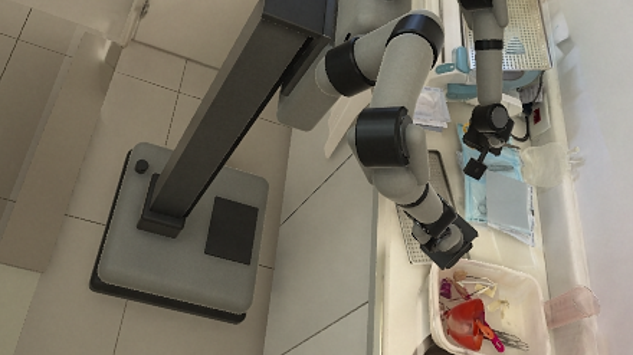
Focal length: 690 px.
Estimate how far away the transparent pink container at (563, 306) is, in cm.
151.8
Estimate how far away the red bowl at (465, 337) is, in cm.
139.5
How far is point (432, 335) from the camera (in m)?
1.486
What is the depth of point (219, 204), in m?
2.203
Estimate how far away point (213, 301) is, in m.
2.057
